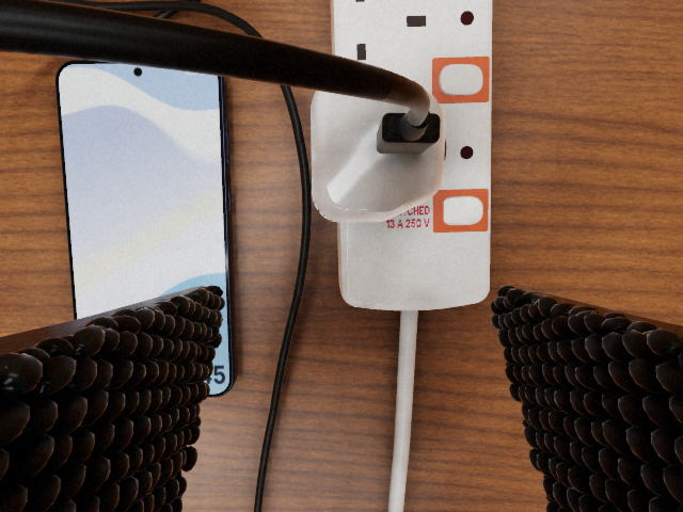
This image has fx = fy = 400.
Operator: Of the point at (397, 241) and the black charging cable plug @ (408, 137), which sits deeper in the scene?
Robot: point at (397, 241)
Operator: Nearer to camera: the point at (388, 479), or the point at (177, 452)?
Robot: point at (177, 452)
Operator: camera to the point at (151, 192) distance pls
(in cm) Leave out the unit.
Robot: 18
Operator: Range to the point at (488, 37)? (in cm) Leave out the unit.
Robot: 16
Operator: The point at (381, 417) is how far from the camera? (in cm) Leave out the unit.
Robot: 20
